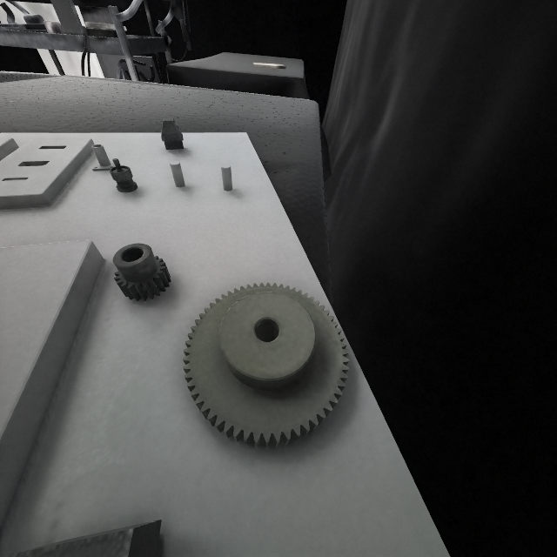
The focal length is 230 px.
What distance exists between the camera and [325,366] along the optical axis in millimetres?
84

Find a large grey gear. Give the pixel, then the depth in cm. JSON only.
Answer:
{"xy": [236, 357], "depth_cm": 7.4}

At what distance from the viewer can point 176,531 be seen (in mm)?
61

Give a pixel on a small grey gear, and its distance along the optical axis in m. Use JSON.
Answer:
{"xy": [137, 269], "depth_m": 0.100}

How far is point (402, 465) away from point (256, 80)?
4.532ft

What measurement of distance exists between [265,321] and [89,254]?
0.10m

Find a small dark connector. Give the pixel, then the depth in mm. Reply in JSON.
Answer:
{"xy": [122, 186], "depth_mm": 175}

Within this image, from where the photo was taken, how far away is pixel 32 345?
7.9 cm

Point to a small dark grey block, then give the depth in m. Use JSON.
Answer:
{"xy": [170, 135], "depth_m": 0.234}

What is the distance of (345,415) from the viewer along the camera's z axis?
0.08 meters

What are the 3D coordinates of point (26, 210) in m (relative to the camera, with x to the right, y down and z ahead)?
(-0.168, -0.046, 0.154)

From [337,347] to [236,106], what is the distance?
49.6 cm

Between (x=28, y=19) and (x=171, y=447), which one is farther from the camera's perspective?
(x=28, y=19)

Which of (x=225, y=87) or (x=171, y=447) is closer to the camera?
(x=171, y=447)

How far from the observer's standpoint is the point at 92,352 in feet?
0.30

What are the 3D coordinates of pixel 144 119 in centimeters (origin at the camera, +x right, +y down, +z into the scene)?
(-19.3, -23.0, 33.3)

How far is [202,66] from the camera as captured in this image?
3.621 ft

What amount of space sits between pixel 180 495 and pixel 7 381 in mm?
63

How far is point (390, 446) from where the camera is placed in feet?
0.25

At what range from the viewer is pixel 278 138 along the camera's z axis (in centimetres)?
31.2

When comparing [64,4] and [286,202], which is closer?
[286,202]
